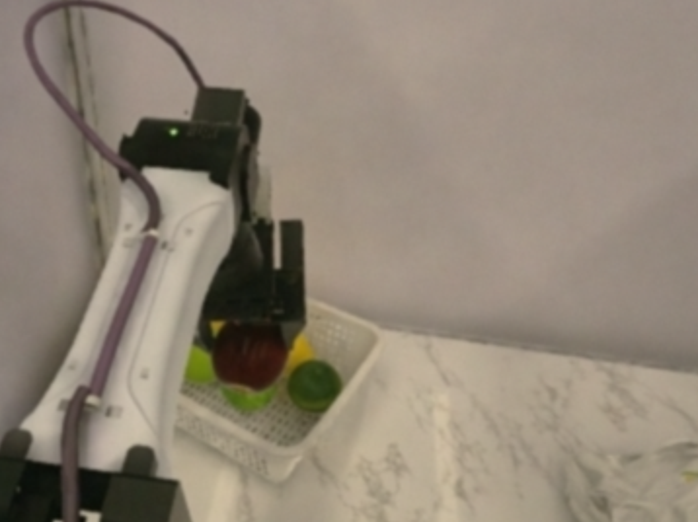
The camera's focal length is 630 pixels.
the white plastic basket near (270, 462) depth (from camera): 72.5 cm
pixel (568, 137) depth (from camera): 84.8 cm
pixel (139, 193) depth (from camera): 34.0 cm
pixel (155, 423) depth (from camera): 25.9 cm
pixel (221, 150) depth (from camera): 36.8 cm
